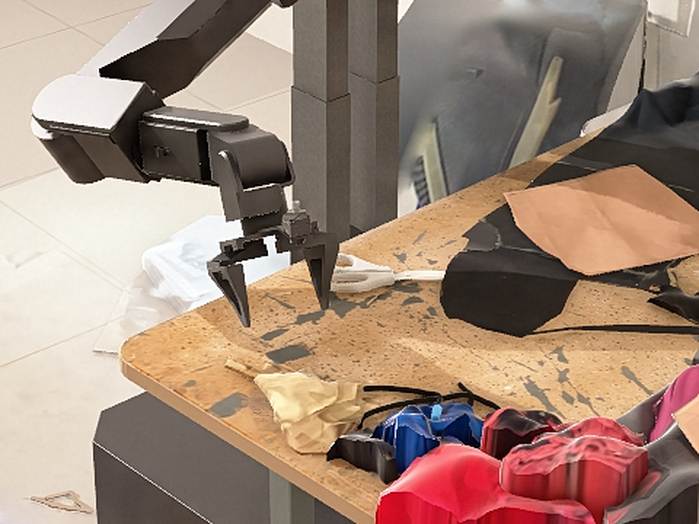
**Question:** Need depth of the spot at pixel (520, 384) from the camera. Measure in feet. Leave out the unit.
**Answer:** 8.7

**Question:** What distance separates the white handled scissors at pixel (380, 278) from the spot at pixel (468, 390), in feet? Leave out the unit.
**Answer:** 0.9

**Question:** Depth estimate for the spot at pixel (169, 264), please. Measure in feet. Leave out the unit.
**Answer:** 14.5

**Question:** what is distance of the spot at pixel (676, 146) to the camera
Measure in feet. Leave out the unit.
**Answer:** 10.5

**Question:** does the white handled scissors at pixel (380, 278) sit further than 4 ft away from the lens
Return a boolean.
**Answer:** True

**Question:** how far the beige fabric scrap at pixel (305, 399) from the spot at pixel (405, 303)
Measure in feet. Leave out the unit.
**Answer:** 0.9

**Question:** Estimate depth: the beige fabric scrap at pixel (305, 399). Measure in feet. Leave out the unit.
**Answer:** 8.4

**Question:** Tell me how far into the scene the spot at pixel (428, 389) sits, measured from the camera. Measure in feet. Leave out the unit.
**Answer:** 8.7

